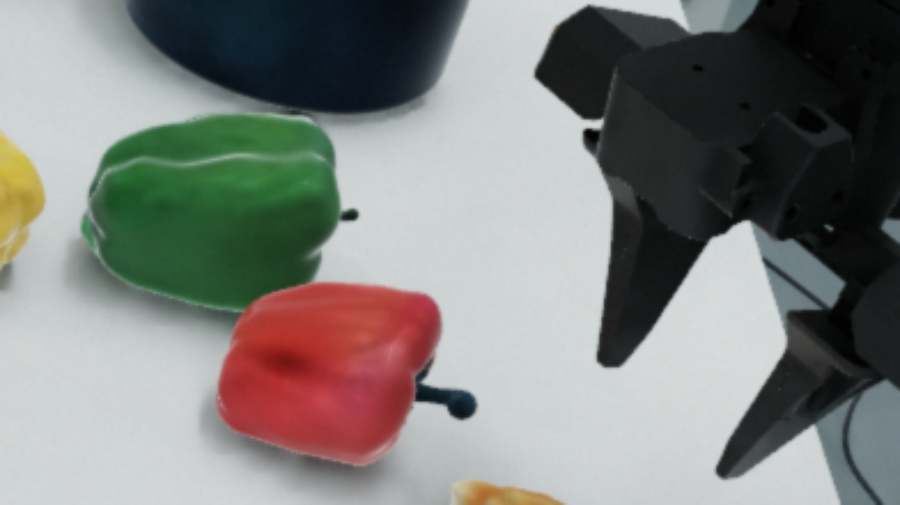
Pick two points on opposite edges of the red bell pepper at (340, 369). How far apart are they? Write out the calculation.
Physical size ≈ 8.8 cm
Endpoints: (230, 349), (474, 395)
Apparent size = sqrt((474 - 230)^2 + (395 - 349)^2) = 248 px
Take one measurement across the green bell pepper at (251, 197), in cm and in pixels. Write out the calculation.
Physical size ≈ 9.9 cm
Endpoints: (96, 256), (337, 165)
Apparent size = sqrt((337 - 96)^2 + (256 - 165)^2) = 258 px
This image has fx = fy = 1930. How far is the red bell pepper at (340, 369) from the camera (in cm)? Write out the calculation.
Distance from the camera = focal length * physical size / apparent size = 1930 * 8.8 / 248 = 68.5 cm
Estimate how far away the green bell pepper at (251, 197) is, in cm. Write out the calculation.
Distance from the camera = focal length * physical size / apparent size = 1930 * 9.9 / 258 = 74.1 cm
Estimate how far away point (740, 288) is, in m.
0.90
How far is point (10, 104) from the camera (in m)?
0.83
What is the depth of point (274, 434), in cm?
69.4
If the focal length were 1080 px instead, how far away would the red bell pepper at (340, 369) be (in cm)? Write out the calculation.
Distance from the camera = focal length * physical size / apparent size = 1080 * 8.8 / 248 = 38.3 cm
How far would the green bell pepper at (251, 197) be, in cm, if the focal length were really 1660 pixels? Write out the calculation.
Distance from the camera = focal length * physical size / apparent size = 1660 * 9.9 / 258 = 63.7 cm
